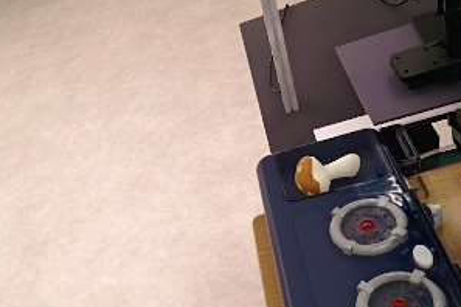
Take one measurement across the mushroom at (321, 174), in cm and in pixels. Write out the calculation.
Actual span: about 8.0 cm
Edges: (295, 176), (356, 172)
Span in the image = sqrt((356 - 295)^2 + (176 - 172)^2) = 61 px
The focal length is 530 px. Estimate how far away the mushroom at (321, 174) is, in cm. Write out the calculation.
Distance from the camera = focal length * actual span / span in the image = 530 * 8.0 / 61 = 69.5 cm
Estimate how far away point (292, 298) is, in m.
0.569
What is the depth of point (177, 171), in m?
1.974
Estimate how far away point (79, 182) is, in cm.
214.9
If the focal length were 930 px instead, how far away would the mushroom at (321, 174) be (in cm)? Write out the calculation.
Distance from the camera = focal length * actual span / span in the image = 930 * 8.0 / 61 = 122.0 cm
